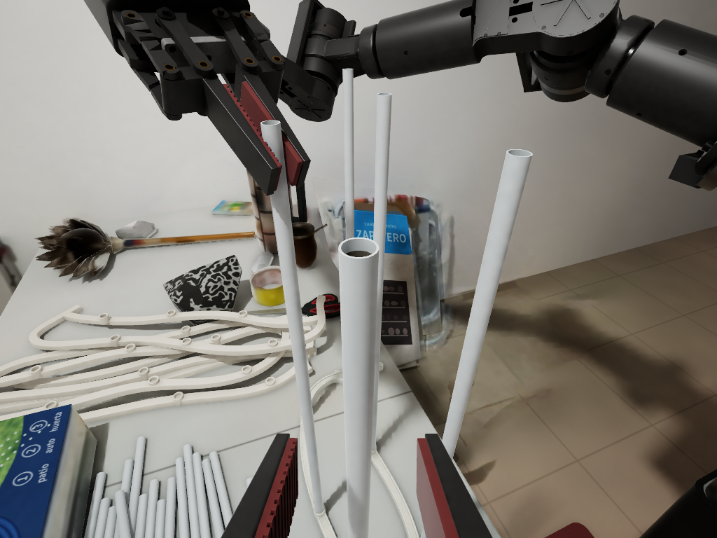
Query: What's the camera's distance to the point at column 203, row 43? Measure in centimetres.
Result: 24 cm.
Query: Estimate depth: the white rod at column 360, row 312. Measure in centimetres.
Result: 11 cm.
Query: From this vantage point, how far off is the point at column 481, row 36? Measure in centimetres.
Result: 44 cm.
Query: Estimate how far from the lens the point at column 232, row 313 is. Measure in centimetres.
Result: 74 cm.
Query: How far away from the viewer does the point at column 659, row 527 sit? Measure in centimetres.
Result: 52 cm.
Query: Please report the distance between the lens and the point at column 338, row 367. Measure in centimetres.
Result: 70 cm.
